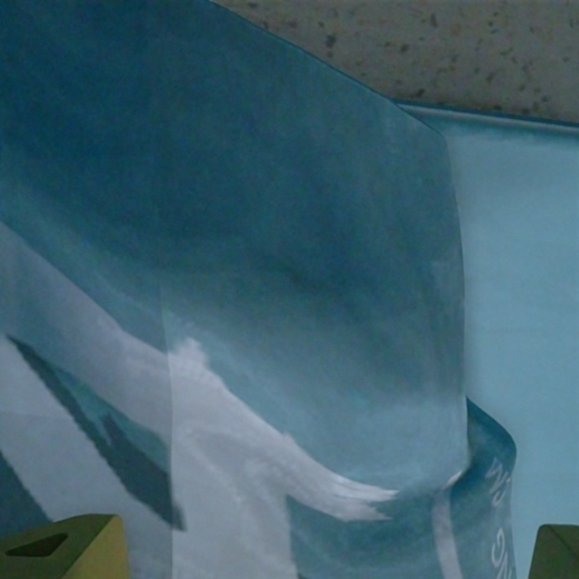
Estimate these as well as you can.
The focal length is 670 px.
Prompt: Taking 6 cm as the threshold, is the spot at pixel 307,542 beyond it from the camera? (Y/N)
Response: Y.

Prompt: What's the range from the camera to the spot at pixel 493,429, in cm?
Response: 11.7 cm.

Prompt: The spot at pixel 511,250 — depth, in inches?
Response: 5.5 in.

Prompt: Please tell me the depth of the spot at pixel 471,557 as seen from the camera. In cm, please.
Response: 11.0 cm.

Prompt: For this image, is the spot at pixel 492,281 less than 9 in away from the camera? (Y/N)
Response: Y.

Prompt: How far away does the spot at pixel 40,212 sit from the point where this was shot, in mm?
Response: 108 mm.

